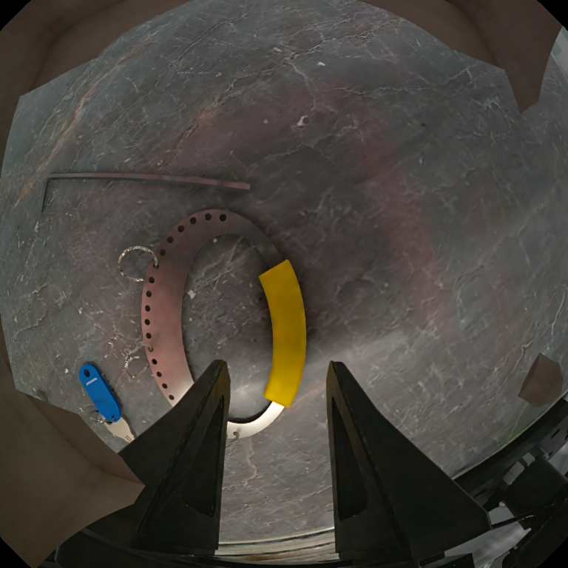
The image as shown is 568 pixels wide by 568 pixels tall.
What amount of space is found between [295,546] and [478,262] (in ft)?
0.998

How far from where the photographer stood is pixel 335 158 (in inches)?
5.05

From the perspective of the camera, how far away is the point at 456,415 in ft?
0.484

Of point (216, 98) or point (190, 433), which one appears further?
point (216, 98)

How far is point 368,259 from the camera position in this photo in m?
0.135

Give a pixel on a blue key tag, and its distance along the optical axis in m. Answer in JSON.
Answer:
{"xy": [99, 384], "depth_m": 0.141}

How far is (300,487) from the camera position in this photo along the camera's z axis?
0.155 m

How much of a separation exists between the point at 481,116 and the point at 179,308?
0.239 m

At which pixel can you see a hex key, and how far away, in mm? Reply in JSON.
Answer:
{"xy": [146, 178], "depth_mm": 125}

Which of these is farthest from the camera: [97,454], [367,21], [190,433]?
[367,21]

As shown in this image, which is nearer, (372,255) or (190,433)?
(190,433)

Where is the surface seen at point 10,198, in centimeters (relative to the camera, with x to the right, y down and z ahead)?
(-23.7, -7.4, 12.9)

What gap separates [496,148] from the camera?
0.125 meters

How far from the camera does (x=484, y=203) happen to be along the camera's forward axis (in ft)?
0.426

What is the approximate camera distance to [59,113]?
12.1 cm

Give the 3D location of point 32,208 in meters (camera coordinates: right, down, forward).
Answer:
(-0.195, -0.058, 0.130)

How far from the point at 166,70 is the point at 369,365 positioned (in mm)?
229

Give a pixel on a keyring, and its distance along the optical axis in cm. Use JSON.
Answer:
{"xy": [286, 353], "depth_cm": 13.4}

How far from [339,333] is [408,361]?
0.049 m

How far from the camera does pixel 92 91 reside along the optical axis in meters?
0.120
